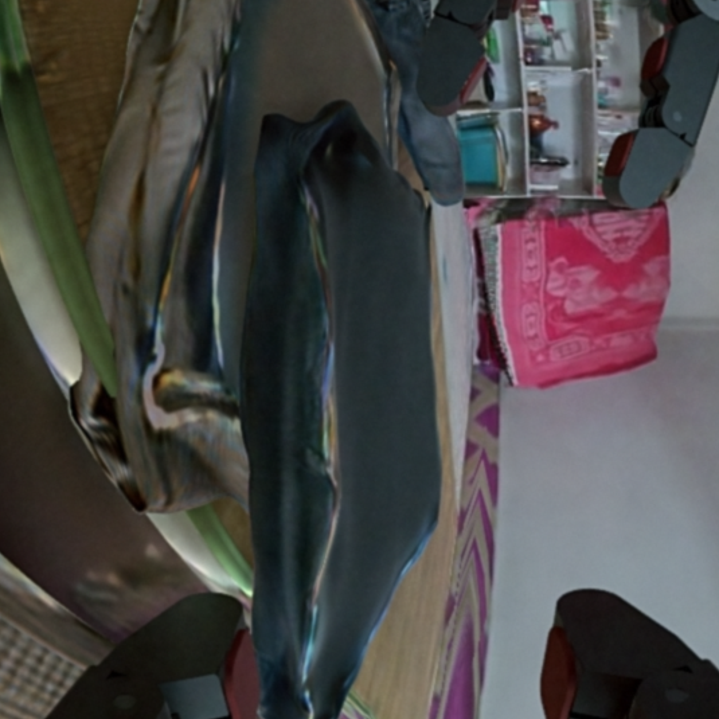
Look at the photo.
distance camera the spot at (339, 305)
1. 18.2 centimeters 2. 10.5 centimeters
1.

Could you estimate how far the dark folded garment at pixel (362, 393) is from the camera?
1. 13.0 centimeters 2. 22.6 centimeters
2.

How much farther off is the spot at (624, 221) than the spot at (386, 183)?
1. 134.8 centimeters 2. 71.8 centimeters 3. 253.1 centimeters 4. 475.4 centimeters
1.

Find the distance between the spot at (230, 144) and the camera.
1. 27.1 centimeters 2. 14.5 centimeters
2.

